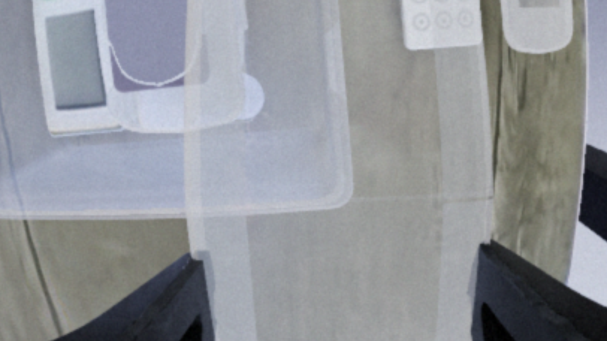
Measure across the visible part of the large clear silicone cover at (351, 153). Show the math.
Physical span ~ 6.2 cm
Edges: (183, 153), (491, 153)
Span in pixels = 491 - 183 = 308 px
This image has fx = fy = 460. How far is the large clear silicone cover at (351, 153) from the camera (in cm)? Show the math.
Depth = focal length * physical span / span in pixels = 460 * 6.2 / 308 = 9.3 cm
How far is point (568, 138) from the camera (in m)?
0.250
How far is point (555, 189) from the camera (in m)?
0.255
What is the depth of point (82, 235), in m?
0.260
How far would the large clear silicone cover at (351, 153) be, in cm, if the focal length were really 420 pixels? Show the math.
Depth = focal length * physical span / span in pixels = 420 * 6.2 / 308 = 8.5 cm
